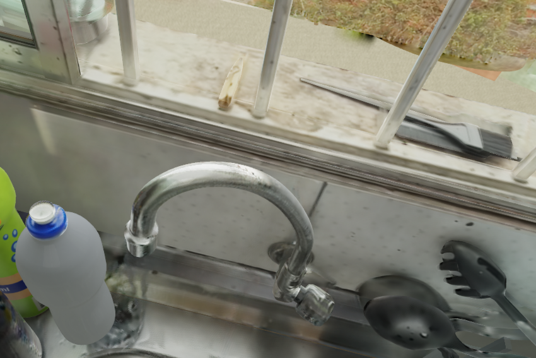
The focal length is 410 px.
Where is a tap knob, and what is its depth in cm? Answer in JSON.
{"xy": [318, 310], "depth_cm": 42.0}
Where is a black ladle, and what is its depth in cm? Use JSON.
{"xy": [402, 320], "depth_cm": 40.0}
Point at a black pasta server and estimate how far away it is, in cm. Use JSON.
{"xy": [492, 286], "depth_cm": 38.8}
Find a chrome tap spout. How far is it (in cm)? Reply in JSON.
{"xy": [234, 177], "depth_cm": 24.6}
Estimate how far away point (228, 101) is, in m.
0.377
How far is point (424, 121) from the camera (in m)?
0.417
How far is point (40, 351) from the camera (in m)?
0.435
